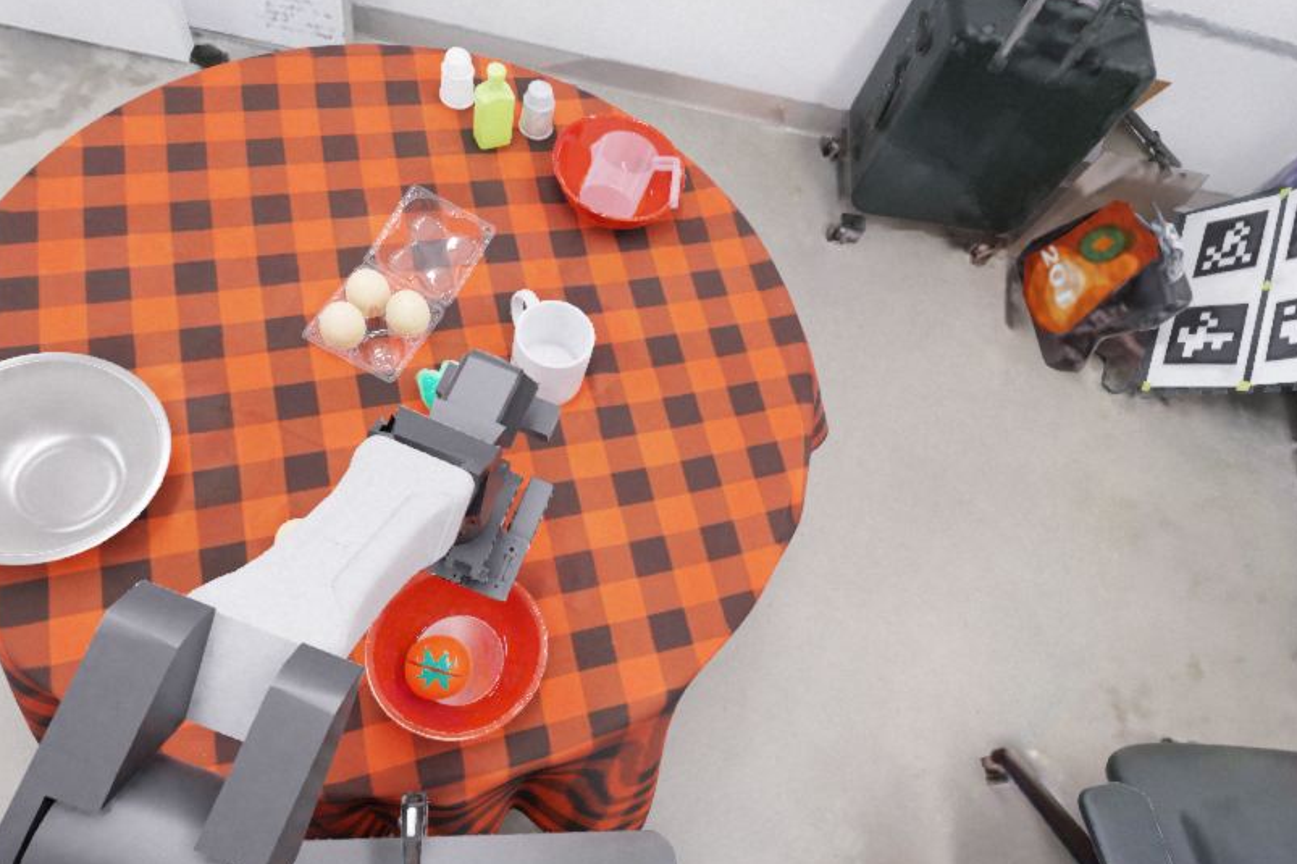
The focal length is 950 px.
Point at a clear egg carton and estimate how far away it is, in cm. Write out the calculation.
Location: (440, 252)
Edges: (346, 360), (458, 208)
Size in pixels = sqrt((458 - 346)**2 + (360 - 208)**2) = 189 px
Real size ~ 21.5 cm
Distance from the camera = focal length * real size / size in pixels = 950 * 21.5 / 189 = 108.1 cm
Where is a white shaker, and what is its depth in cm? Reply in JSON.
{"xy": [454, 97], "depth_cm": 118.4}
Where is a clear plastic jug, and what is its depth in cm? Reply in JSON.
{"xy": [609, 184], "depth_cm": 112.4}
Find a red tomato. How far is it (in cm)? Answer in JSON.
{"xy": [430, 680], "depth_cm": 87.1}
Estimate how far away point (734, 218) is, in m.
1.249
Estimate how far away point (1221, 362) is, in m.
2.188
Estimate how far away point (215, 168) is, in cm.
107.4
